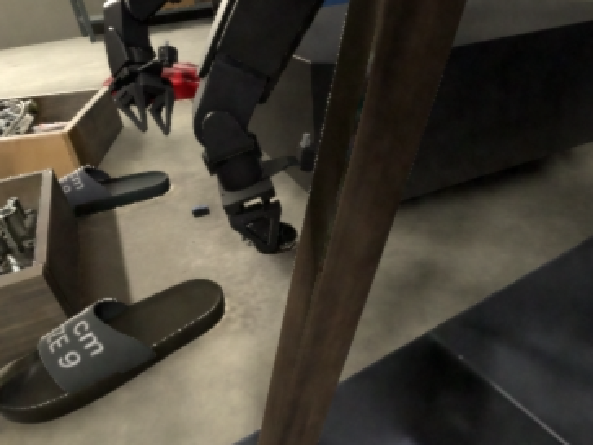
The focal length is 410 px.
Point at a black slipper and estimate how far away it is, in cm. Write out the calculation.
Location: (145, 336)
Opposite edges: (83, 311), (127, 381)
Size in the image = sqrt((127 - 83)^2 + (381 - 311)^2) = 83 px
Physical size ≈ 9.0 cm
Depth = focal length * physical size / size in the image = 410 * 9.0 / 83 = 44.5 cm
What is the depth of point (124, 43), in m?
0.740
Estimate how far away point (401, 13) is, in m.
0.169
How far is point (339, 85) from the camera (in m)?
0.195
